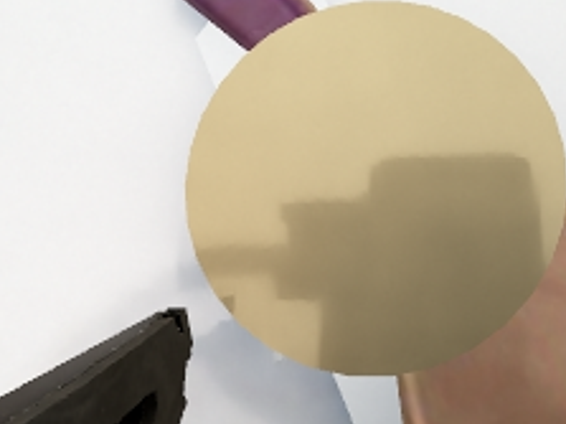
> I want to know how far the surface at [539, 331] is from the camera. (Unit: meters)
0.132
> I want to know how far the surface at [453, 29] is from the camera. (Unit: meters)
0.123
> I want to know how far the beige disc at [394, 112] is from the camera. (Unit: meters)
0.125
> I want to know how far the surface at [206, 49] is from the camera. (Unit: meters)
0.171
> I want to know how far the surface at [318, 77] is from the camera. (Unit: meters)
0.132
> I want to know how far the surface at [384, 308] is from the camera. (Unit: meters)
0.119
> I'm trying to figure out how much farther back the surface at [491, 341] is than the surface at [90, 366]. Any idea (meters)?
0.051
